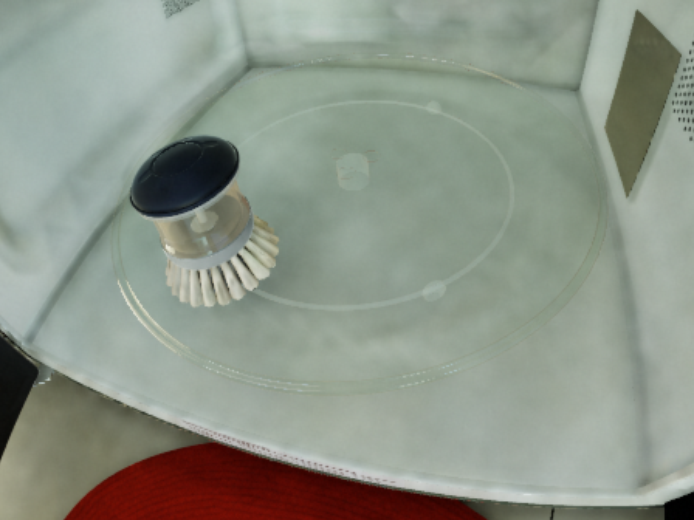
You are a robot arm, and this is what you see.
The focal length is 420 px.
The estimated depth of the scrub brush at (203,257) from the camera is 201mm.
In this image, the depth of the spot at pixel (499,406) is roughly 192mm.
Comparing the spot at pixel (10,189) and the spot at pixel (84,133), the smaller distance from the camera belongs to the spot at pixel (10,189).
The straight-line distance between the spot at pixel (499,406) and the scrub brush at (203,257) is 164mm.
The image puts the spot at pixel (67,16) at a depth of 239mm.
The 3D distance between the spot at pixel (84,133) and the spot at pixel (67,16) comes to 98mm.
From where the picture was taken, the spot at pixel (28,279) is about 251mm away.
